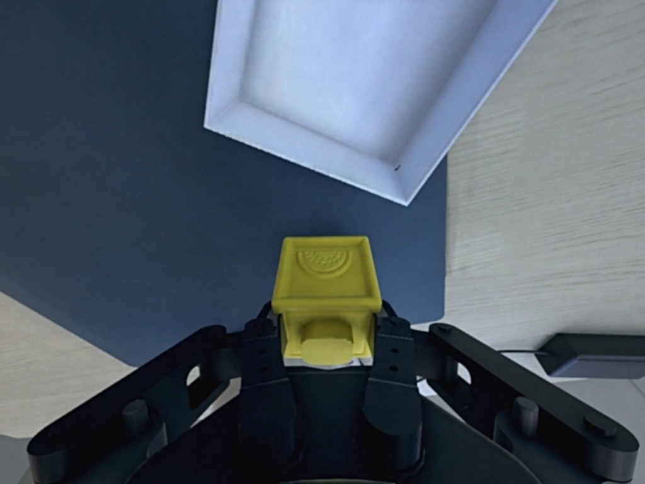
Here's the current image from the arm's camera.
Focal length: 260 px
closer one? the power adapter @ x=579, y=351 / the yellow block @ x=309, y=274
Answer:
The yellow block is nearer the lens.
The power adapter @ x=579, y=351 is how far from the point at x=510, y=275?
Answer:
5.4 inches or so.
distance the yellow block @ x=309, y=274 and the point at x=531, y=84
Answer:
Close to 6.0 inches.
